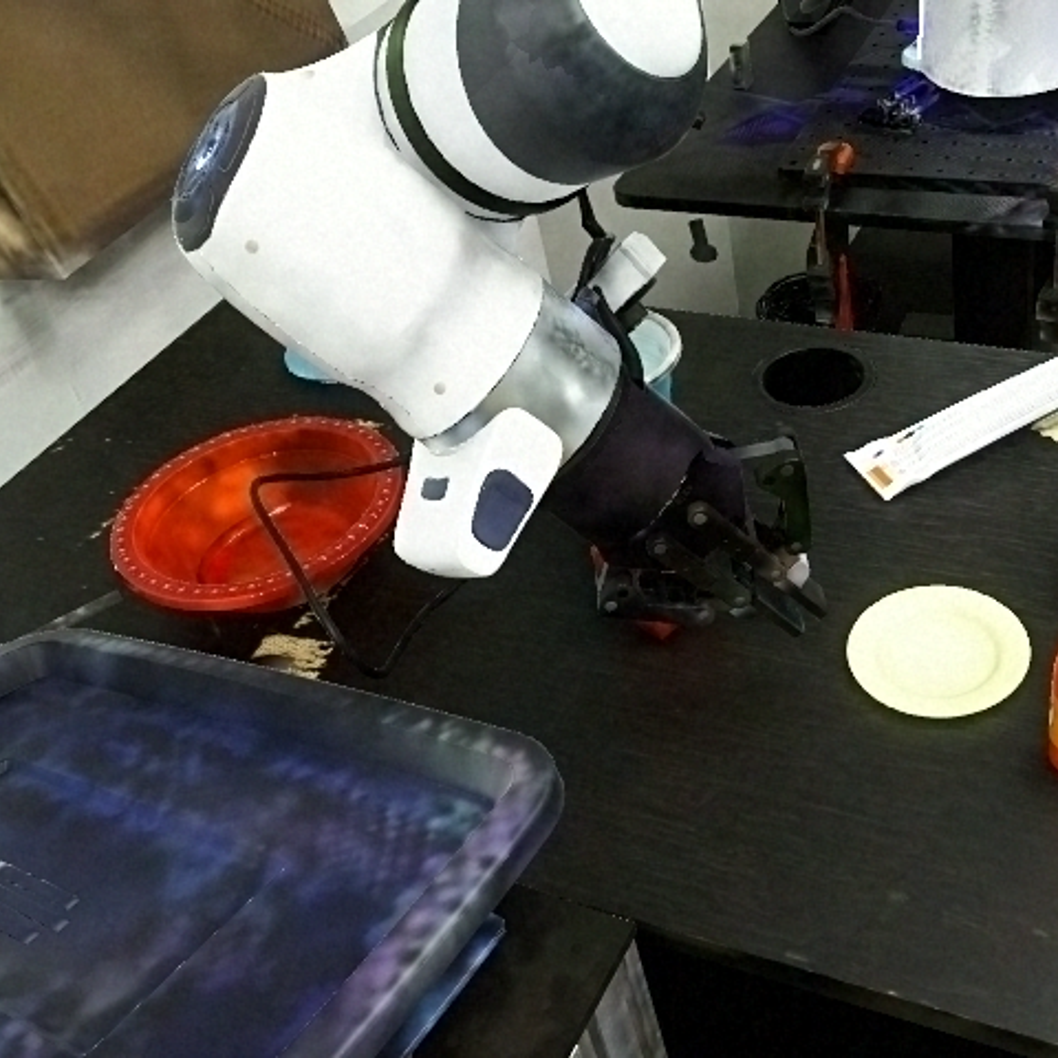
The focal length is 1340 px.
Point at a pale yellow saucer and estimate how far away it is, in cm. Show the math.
Pixel: (909, 631)
Endpoints: (846, 652), (1029, 652)
Apparent size = 1029 − 846 = 183 px
Actual size ≈ 9.6 cm
Distance from the camera = focal length × actual size / apparent size = 1340 × 9.6 / 183 = 70.3 cm
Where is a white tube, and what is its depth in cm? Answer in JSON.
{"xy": [1050, 397], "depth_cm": 84.8}
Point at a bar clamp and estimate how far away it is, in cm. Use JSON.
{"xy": [823, 287], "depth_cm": 111.2}
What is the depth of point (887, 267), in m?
2.49
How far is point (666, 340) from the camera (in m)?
0.78
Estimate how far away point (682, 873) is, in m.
0.64
